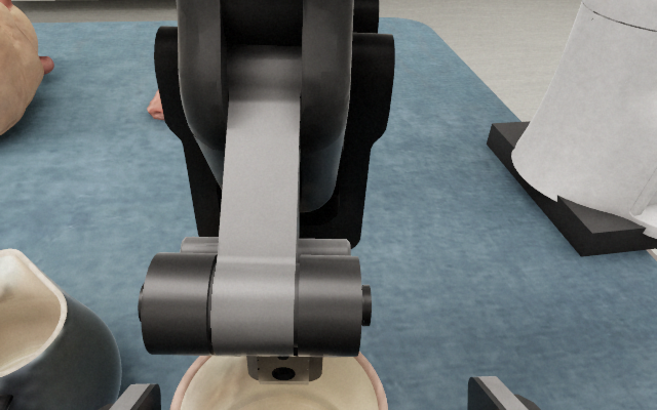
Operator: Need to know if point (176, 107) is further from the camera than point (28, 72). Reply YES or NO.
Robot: NO
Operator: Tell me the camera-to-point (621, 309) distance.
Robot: The z-distance from the camera to point (621, 309) is 34.8 centimeters.
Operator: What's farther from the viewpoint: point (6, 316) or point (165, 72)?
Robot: Out of point (6, 316) and point (165, 72), the one further from the camera is point (6, 316).
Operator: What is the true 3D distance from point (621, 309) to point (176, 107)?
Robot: A string stretched from point (621, 309) to point (176, 107) would measure 35.9 centimeters.
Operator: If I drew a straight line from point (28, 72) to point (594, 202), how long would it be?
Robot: A string stretched from point (28, 72) to point (594, 202) would measure 52.6 centimeters.
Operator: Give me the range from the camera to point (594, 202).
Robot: The camera sees point (594, 202) at a depth of 39.6 centimeters.
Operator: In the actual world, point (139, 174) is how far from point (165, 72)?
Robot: distance from point (139, 174) to point (165, 72) is roughly 39.5 centimeters
